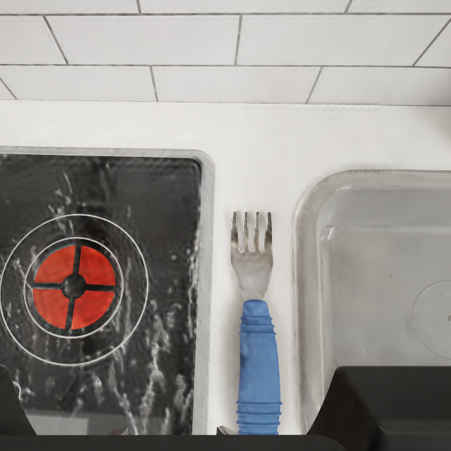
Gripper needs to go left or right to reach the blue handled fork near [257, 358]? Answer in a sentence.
The blue handled fork near [257, 358] is positioned to the gripper's right.
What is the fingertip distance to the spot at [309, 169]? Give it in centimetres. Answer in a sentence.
Measured at the fingertips, my distance to the spot at [309, 169] is 17.7 centimetres.
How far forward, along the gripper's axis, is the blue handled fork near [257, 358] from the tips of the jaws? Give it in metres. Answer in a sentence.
The approach depth from the fingertips to the blue handled fork near [257, 358] is about 0.055 metres.
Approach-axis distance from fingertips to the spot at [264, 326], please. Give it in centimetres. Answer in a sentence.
The approach-axis offset between the TCP and the spot at [264, 326] is 6.7 centimetres.
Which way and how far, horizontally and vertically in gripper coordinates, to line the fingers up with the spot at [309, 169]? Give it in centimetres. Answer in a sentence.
To line the gripper up with the spot at [309, 169] in its own frame, it should move 8.8 centimetres to the right and 7.4 centimetres up.
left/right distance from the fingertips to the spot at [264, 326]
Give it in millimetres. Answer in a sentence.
In the left-right direction, the spot at [264, 326] is displaced from the claw by 50 millimetres to the right.
